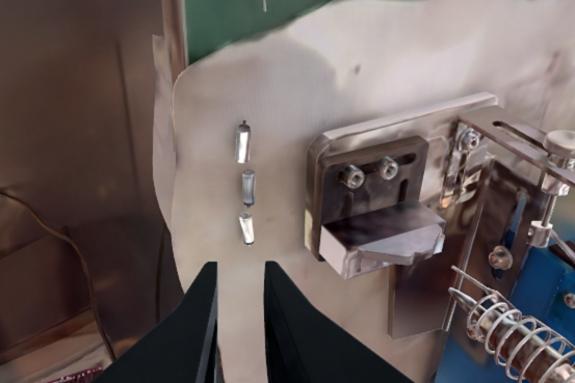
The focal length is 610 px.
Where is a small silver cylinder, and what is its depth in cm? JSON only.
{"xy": [241, 131], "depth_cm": 22.2}
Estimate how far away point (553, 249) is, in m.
0.27
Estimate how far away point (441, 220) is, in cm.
25.2
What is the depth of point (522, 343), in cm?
18.8
